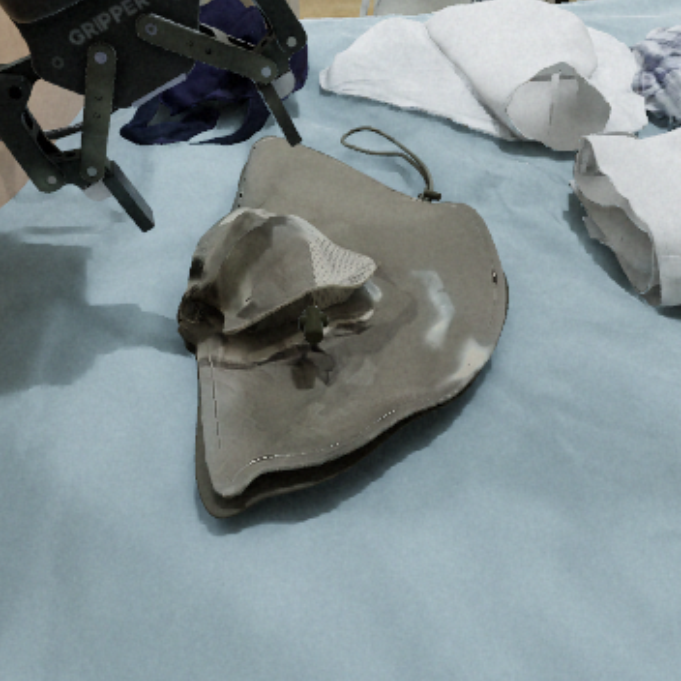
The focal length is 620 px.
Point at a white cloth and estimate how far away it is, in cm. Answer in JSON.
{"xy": [418, 66], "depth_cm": 71.5}
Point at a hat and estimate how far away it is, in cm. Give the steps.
Position in the image: (339, 322)
Edge pixels: (179, 335), (508, 295)
Span in the image = √((508 − 179)² + (335 − 295)²) = 331 px
Physical span ≈ 19.5 cm
Distance from the camera = focal length × physical span ÷ span in the image = 620 × 19.5 ÷ 331 = 36.5 cm
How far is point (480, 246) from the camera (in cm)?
41.3
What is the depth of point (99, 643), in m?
0.209
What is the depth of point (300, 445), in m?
0.268
